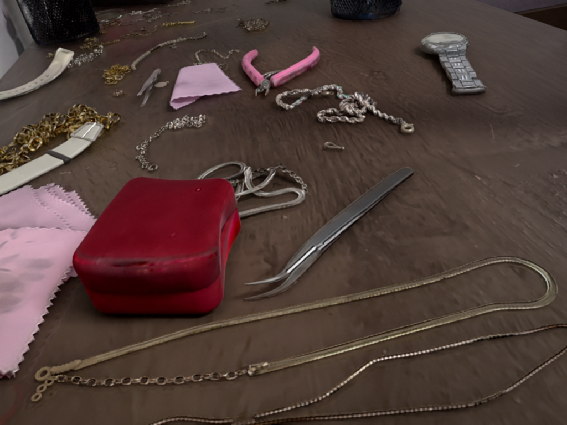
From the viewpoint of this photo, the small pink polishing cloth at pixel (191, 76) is 38.2 cm away.
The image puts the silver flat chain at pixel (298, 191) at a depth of 23.2 cm.
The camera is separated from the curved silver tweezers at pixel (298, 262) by 18.1 cm.
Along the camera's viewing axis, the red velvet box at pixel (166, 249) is 15.9 cm out.
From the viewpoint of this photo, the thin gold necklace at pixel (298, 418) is 13.5 cm away.
